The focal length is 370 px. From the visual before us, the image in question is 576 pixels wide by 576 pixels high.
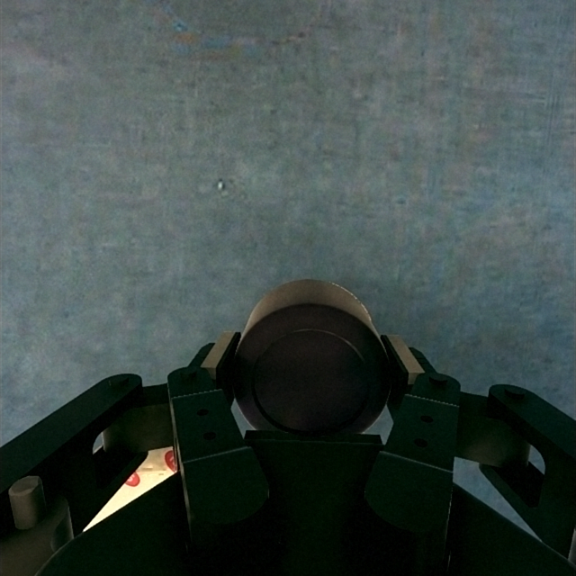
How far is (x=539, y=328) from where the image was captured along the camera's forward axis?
0.709ft

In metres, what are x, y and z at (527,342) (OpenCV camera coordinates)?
(0.140, 0.032, 0.216)

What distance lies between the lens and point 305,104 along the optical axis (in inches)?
8.03

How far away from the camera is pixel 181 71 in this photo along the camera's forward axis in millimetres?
201

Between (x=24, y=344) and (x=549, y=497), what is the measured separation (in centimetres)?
24.3

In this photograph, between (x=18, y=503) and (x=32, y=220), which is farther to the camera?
(x=32, y=220)

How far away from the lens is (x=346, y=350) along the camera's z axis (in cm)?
12.6

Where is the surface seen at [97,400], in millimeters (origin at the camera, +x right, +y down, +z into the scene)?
(-49, 29, 95)

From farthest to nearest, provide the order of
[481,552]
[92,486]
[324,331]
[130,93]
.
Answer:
[130,93] > [324,331] > [92,486] > [481,552]

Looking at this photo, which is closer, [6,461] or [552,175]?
[6,461]

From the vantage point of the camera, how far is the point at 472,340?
0.707 feet

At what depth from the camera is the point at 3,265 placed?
20.6 centimetres

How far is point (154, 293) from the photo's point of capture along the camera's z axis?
0.686ft

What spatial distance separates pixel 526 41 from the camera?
8.05 inches

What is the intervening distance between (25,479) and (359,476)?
0.204ft

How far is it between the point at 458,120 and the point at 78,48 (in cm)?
21.1

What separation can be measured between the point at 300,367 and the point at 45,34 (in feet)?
0.73
